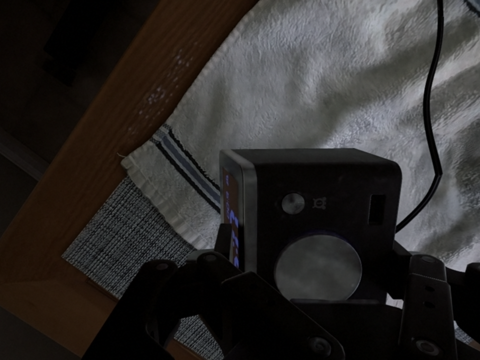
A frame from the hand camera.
How far would my fingertips travel in a straight line to get to the black clock power cord in centimetres? Reply in plain English.
approx 12.5cm
